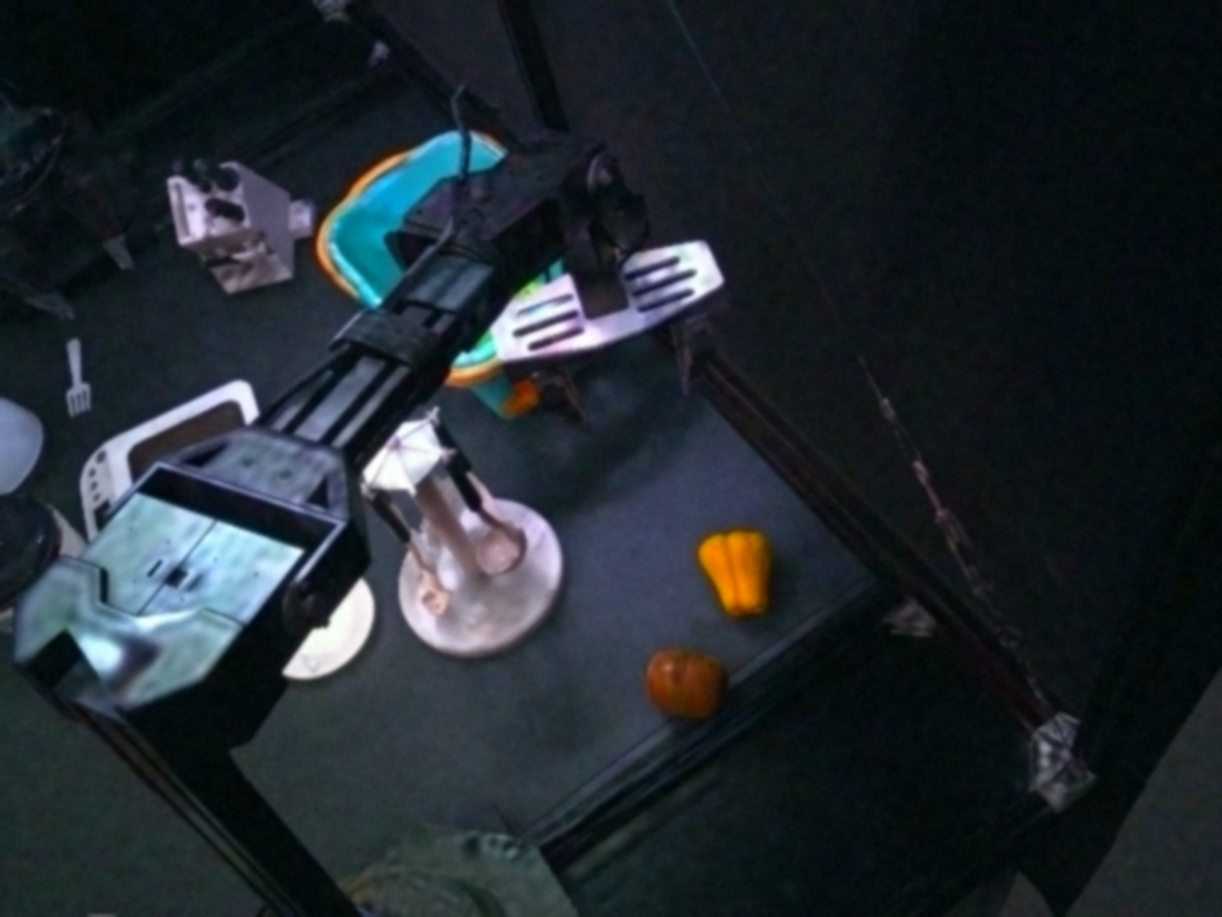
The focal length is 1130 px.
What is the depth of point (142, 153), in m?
1.330
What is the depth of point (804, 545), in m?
0.885
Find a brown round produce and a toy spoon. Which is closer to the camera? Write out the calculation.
Brown round produce: at (690, 677), depth: about 80.1 cm
Toy spoon: at (426, 589), depth: about 88.7 cm
Depths: 80.1 < 88.7
Closer to the camera: brown round produce
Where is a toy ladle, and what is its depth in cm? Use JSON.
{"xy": [497, 556], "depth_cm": 89.2}
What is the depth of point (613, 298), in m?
0.699
